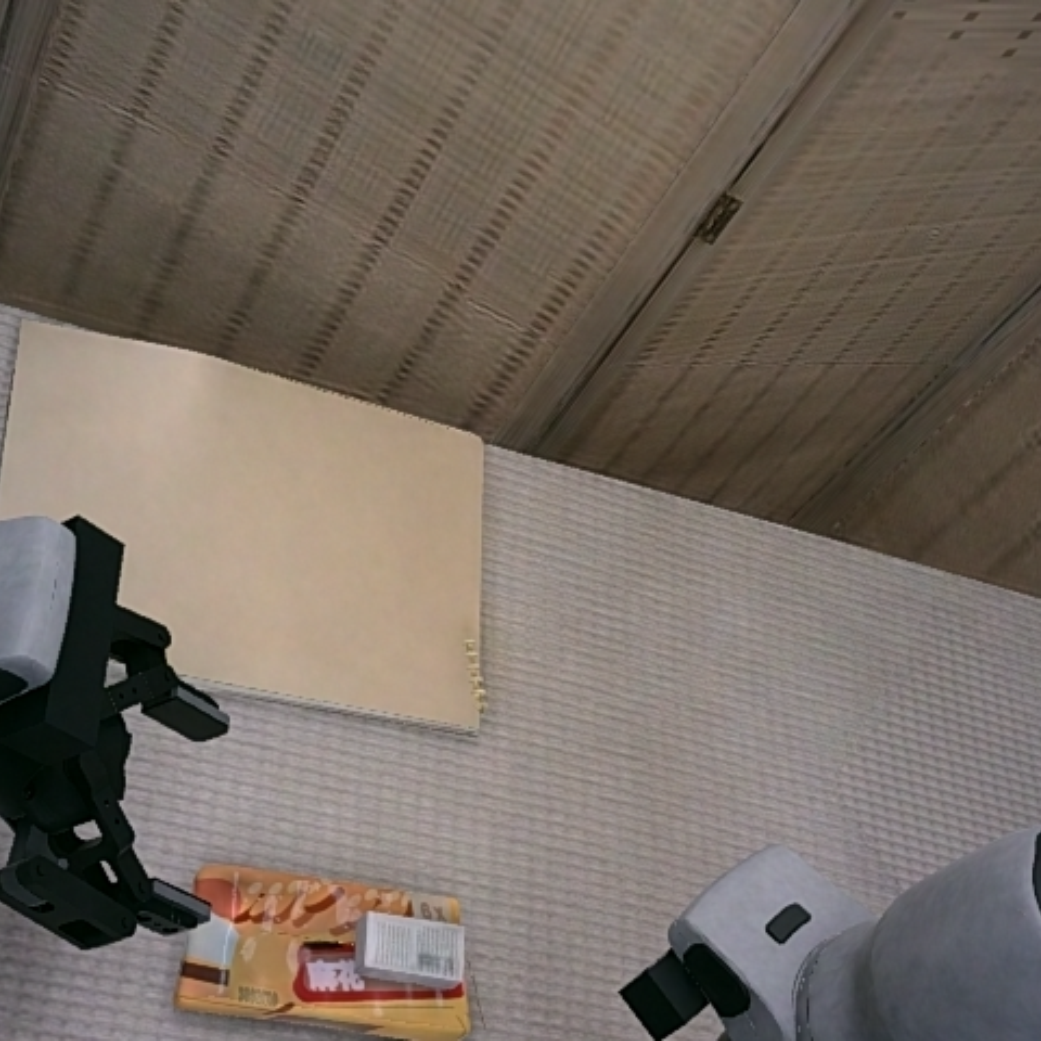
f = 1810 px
Taking its longest dimension, the small white box near (417, 950) measures about 2 inches.
The camera sees the small white box near (417, 950) at a depth of 37 inches.
From the lens, the yellow food box near (270, 937) is about 36 inches away.
The estimated distance from the yellow food box near (270, 937) to the small white box near (417, 950) is 3 inches.
